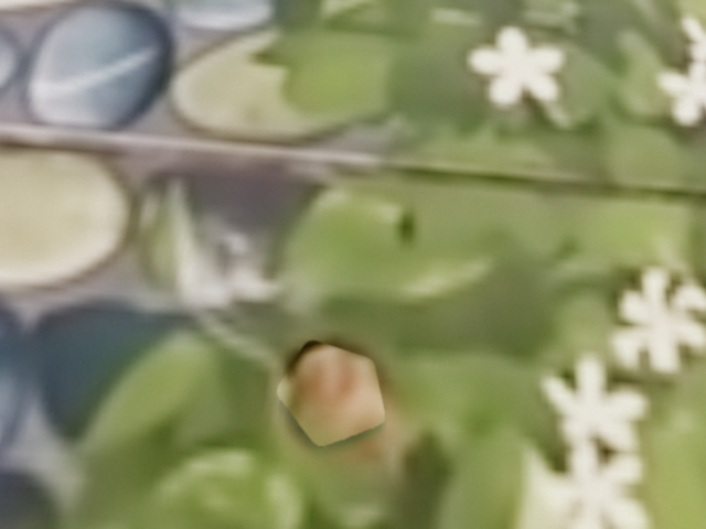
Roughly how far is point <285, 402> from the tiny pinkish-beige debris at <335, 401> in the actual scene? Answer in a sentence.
From point <285, 402> to the tiny pinkish-beige debris at <335, 401> it is 10 mm.
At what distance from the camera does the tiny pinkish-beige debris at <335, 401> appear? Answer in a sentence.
From the viewpoint of this photo, the tiny pinkish-beige debris at <335, 401> is 140 mm away.
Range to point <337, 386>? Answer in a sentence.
Along the camera's viewing axis, point <337, 386> is 141 mm out.
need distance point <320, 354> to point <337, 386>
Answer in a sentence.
Measured in 3D, the distance from point <320, 354> to point <337, 386> is 7 mm.
